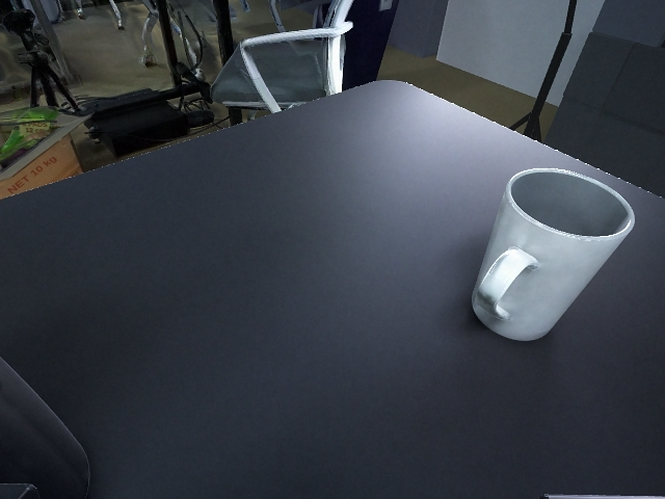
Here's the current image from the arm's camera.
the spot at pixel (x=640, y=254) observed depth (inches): 18.5
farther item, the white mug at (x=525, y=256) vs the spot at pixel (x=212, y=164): spot at pixel (x=212, y=164)
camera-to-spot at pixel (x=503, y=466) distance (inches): 11.9
